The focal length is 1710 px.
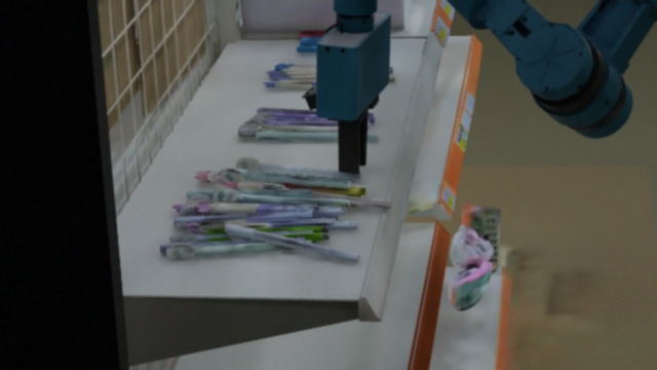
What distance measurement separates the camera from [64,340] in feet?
5.381

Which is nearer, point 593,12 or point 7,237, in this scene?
point 7,237

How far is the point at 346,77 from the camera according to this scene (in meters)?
1.835

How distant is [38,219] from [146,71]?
533mm

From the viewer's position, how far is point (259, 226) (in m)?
1.810

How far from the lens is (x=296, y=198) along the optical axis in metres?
1.857

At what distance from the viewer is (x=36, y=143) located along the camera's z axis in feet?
5.147

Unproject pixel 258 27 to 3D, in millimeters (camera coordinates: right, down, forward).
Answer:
(-105, -234, 2548)

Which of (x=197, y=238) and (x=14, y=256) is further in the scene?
(x=197, y=238)

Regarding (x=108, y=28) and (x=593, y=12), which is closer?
(x=593, y=12)

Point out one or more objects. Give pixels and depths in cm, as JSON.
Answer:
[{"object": "mint pen", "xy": [171, 253], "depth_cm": 175.7}, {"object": "light blue pen", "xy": [295, 193], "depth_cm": 186.0}]

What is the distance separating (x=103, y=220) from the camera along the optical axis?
1.589 metres

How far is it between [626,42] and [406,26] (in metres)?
0.839

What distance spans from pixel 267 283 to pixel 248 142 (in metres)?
0.421

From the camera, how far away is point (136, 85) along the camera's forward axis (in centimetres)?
208.3

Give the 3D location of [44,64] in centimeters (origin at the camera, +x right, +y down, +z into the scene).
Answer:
(-25.5, -10.8, 154.0)

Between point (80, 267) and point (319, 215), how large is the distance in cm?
32.0

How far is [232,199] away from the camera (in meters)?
1.864
